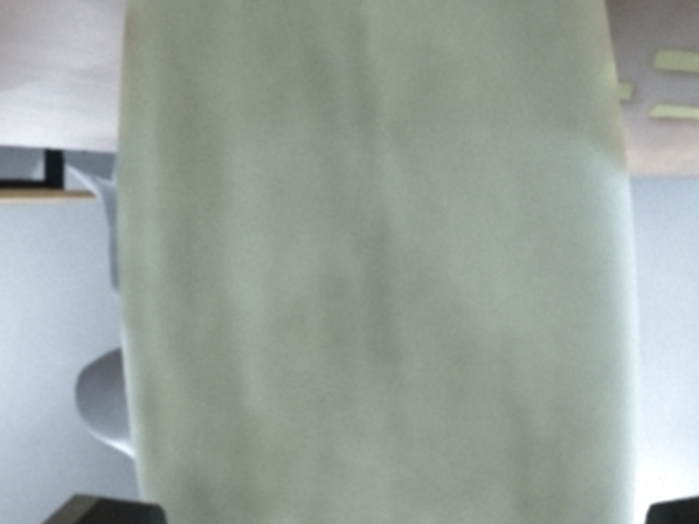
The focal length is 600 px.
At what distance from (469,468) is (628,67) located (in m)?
0.191

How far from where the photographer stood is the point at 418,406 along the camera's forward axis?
7.9cm

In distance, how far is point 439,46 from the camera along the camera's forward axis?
0.251ft

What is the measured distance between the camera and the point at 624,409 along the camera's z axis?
0.101 m

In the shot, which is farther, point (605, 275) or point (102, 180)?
point (102, 180)

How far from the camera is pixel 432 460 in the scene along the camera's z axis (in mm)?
80

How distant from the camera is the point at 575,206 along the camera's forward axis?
87mm

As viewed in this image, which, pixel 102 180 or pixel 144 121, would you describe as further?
pixel 102 180

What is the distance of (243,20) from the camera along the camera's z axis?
8.0 centimetres

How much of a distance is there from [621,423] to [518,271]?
0.043 metres

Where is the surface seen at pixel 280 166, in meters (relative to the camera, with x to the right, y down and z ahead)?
(-0.009, -0.013, 0.080)

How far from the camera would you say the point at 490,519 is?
82mm

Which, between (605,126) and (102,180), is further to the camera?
(102,180)

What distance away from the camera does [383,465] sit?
0.080 m

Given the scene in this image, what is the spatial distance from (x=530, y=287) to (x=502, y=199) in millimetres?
13

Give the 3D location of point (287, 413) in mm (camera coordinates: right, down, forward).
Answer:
(-9, 21, 83)

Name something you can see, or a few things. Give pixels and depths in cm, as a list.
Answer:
- cream colored bin [325,353]: 8.0 cm

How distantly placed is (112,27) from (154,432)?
12.9 cm
